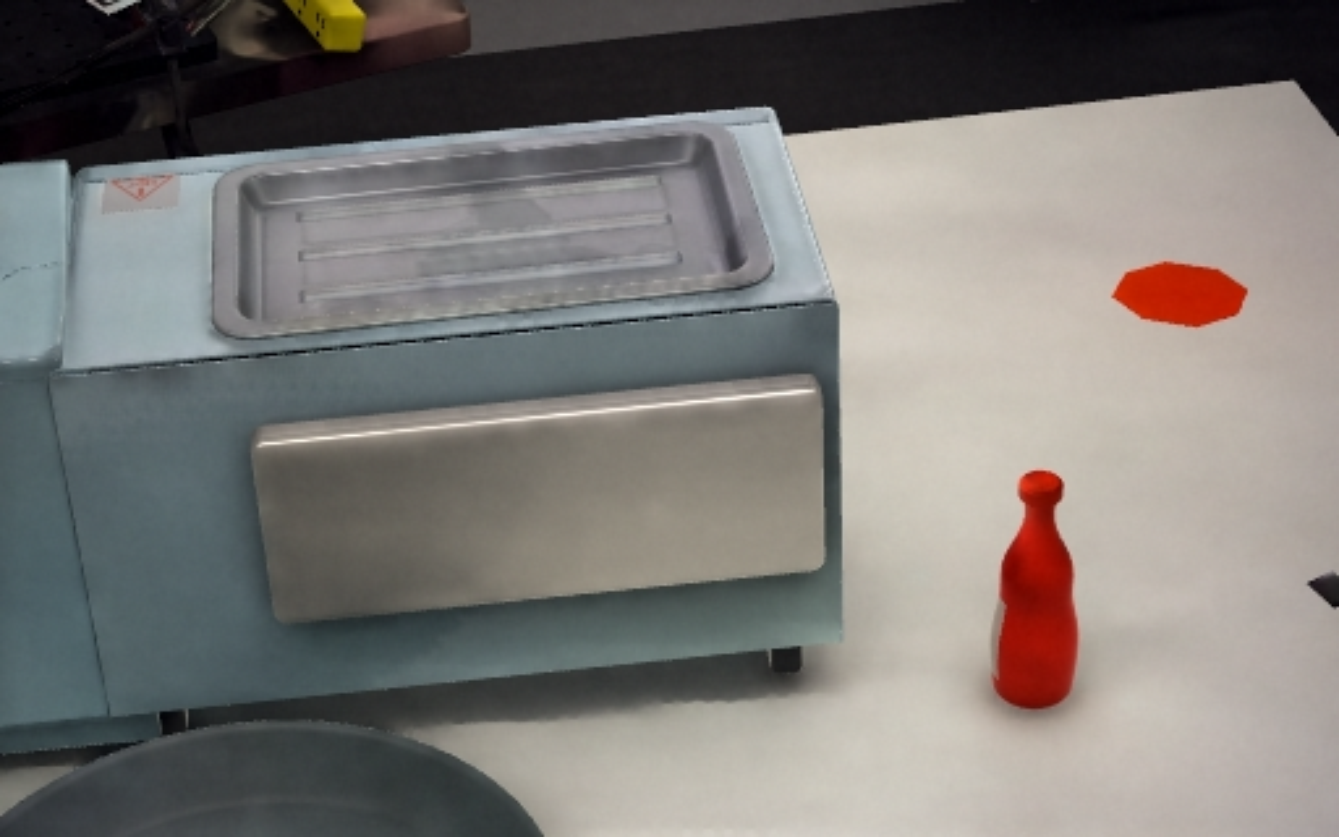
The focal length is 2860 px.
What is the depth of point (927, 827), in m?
1.193
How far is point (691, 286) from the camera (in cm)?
115.7
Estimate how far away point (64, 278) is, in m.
1.184
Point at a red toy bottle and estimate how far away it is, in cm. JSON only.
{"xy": [1036, 613], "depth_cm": 122.5}
